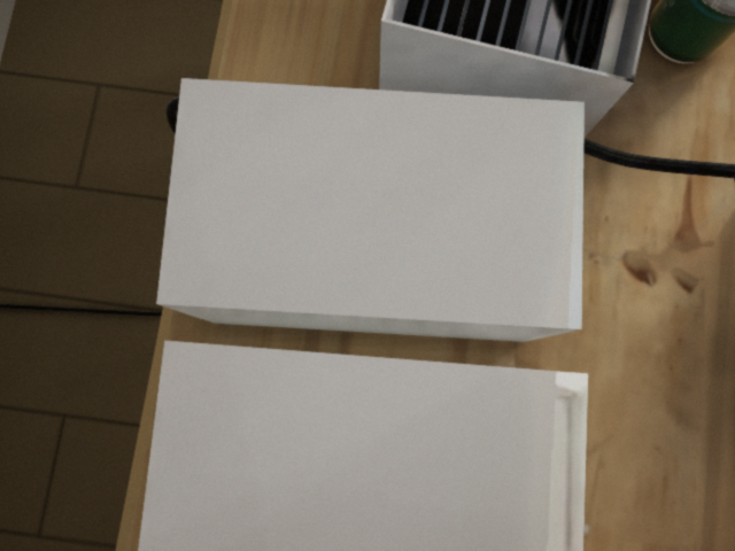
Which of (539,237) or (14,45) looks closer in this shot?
(539,237)

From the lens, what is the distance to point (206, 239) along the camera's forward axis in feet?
0.843

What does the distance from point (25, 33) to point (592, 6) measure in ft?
4.210

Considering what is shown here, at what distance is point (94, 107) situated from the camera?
4.076 feet

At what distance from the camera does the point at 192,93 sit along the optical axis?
26.6 centimetres

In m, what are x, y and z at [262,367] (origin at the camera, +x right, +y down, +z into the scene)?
(-0.041, 0.036, 0.252)

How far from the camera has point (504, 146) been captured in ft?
0.860

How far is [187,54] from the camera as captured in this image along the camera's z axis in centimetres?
125.8

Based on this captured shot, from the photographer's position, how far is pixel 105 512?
113.1 cm

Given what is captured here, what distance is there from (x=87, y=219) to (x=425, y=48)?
106.7cm

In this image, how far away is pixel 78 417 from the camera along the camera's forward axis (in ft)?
3.790

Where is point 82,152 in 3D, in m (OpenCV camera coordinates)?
(-0.536, -0.232, 1.229)

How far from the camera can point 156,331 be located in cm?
117.8

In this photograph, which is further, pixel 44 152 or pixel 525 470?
pixel 44 152

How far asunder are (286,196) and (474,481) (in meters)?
0.132

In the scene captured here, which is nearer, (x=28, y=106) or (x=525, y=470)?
(x=525, y=470)

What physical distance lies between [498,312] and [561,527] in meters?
0.083
